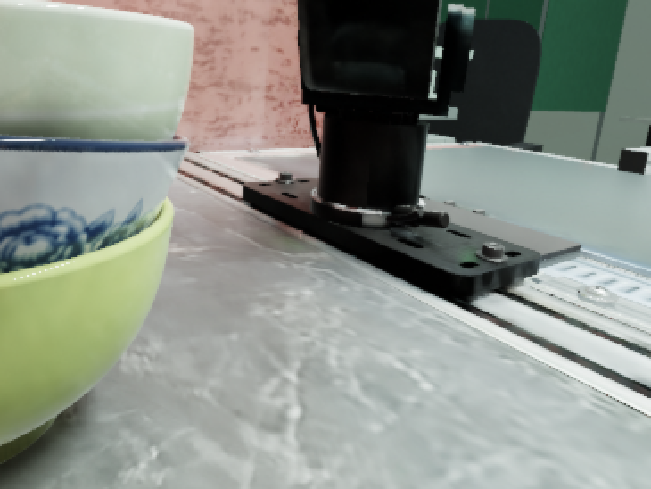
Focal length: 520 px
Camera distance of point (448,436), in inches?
About 6.0 in.
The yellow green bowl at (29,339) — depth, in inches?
About 3.6 in.
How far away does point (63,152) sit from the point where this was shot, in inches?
About 3.2 in.
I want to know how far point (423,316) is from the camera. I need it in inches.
About 8.8 in.
